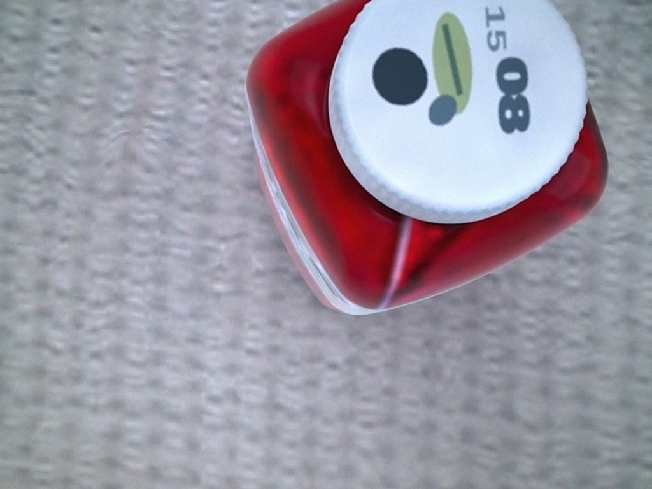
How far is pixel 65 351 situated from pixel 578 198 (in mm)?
194

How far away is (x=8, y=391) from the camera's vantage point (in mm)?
387

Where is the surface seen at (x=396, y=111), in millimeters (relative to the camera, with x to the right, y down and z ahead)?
(11, -21, 207)

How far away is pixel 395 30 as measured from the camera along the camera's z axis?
208 millimetres

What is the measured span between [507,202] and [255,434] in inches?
7.70

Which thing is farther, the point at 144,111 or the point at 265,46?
the point at 144,111

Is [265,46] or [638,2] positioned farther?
[638,2]

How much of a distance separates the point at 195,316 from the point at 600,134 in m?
0.174

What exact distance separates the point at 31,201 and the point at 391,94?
0.210 m

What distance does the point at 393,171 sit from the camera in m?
0.206

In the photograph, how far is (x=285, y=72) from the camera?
0.786 feet

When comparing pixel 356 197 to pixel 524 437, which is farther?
pixel 524 437

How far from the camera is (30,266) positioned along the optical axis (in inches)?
15.38

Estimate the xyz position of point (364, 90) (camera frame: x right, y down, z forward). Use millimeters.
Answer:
(6, -24, 207)

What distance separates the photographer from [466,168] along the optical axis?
0.679 ft

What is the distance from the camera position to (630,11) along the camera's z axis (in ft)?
1.317

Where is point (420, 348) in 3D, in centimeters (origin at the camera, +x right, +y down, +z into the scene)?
(2.8, 3.0, 39.0)

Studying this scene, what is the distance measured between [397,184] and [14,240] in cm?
21.2

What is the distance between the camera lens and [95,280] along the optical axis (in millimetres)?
390

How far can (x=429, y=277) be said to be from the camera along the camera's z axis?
243 millimetres

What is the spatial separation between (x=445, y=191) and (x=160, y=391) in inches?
7.85
